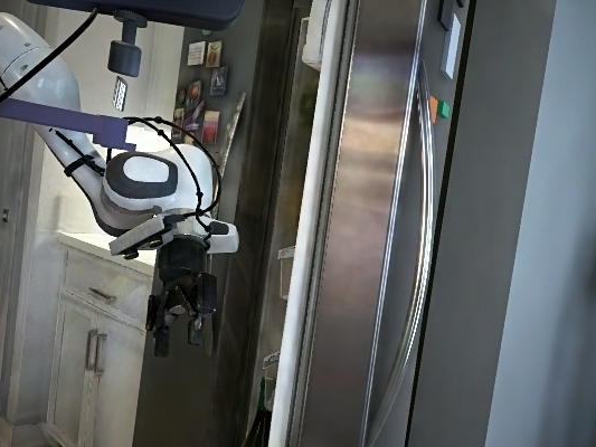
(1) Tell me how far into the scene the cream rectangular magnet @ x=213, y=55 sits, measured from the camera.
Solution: 1.79 m
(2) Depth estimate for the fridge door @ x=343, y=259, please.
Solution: 0.94 m
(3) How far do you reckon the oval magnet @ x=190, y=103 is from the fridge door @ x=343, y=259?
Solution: 1.08 m
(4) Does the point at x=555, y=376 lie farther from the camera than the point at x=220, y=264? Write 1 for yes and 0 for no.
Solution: 0
